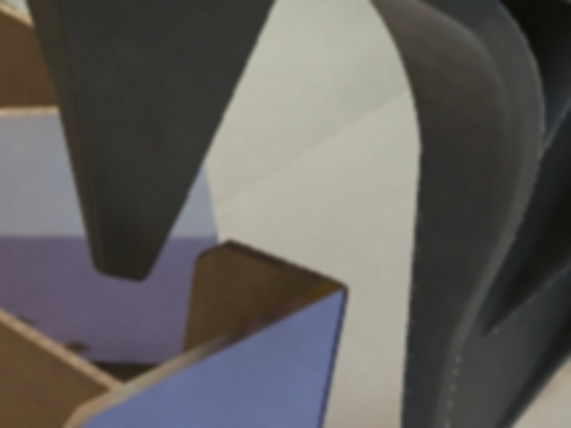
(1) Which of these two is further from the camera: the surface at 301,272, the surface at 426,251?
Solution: surface at 301,272
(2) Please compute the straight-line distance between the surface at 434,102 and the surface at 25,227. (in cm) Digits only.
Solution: 26.4
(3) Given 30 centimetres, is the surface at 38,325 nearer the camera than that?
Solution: No.
